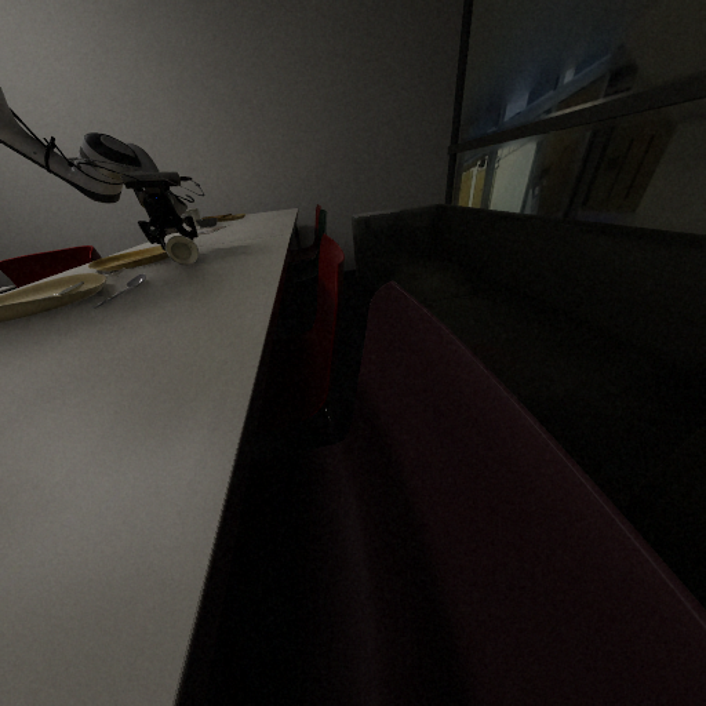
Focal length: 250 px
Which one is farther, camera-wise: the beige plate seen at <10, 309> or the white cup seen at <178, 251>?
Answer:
The white cup.
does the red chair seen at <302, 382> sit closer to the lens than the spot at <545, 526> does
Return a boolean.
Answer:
False
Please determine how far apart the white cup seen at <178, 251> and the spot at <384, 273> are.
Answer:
124.5 centimeters.
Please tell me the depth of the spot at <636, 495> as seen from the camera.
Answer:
32.4 centimeters.
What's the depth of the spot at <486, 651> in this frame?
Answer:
15.6 centimeters.
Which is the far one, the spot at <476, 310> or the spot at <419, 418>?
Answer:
The spot at <476, 310>.
